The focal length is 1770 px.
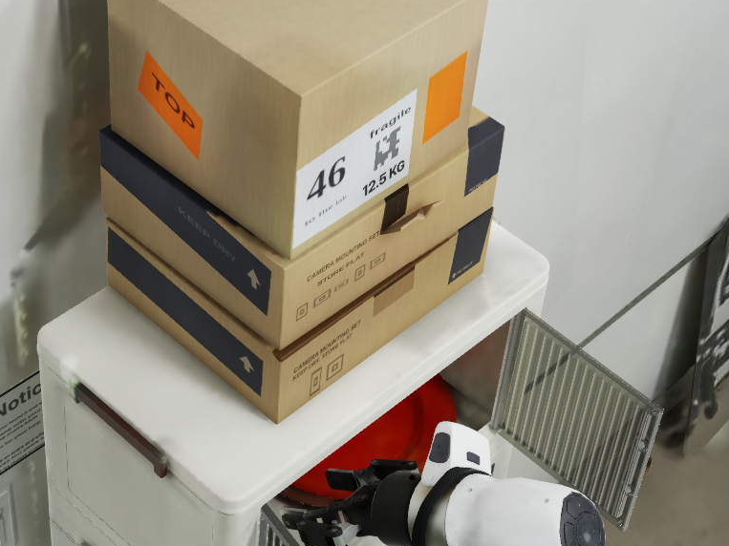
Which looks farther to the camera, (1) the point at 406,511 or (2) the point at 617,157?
(2) the point at 617,157

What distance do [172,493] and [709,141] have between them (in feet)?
5.429

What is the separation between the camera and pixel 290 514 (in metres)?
1.788

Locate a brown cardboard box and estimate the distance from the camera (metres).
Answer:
(214, 55), 1.488 metres

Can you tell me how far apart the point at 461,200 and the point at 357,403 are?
0.223m

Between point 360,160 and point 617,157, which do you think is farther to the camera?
point 617,157

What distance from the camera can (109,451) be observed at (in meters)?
1.756

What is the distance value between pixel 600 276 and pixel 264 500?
147.6cm

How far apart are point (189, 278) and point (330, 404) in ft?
0.602

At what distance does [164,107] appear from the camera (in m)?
1.583

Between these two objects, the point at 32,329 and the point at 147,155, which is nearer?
the point at 147,155

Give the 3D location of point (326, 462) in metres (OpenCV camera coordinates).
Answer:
(-0.043, 0.216, 2.017)

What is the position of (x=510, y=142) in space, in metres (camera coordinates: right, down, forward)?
(0.207, -0.184, 2.500)

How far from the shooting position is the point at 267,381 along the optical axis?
5.464 ft

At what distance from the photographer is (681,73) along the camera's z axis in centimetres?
282.9

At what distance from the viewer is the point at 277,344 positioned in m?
1.630

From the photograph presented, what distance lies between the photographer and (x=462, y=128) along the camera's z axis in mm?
1670

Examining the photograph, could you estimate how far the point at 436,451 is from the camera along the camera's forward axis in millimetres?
1696
